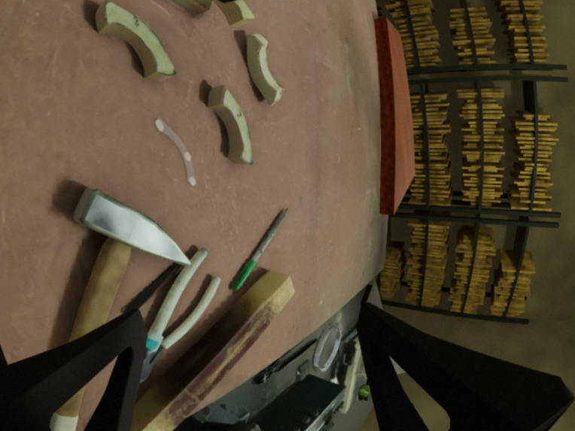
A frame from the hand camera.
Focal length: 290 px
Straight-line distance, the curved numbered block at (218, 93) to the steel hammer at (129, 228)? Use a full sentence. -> The real-world distance between the curved numbered block at (218, 93) and the steel hammer at (129, 228) is approximately 6.6 inches.
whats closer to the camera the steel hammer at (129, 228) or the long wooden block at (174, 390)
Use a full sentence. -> Comparing how far the steel hammer at (129, 228) and the long wooden block at (174, 390) are from the camera, the nearer is the steel hammer.
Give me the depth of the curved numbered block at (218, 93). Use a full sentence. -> Looking through the camera, the curved numbered block at (218, 93) is about 11.1 inches away.
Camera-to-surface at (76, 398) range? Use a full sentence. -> The camera sees the surface at (76, 398) at a depth of 6.7 inches.
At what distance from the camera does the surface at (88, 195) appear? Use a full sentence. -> The estimated depth of the surface at (88, 195) from the camera is 7.1 inches.
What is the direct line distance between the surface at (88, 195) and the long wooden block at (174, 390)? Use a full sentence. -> The direct distance between the surface at (88, 195) and the long wooden block at (174, 390) works out to 8.2 inches.
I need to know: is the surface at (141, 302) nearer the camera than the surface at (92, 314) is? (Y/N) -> N
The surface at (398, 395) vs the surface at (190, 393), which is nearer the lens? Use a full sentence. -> When the surface at (398, 395) and the surface at (190, 393) are compared by distance to the camera, the closer is the surface at (398, 395).
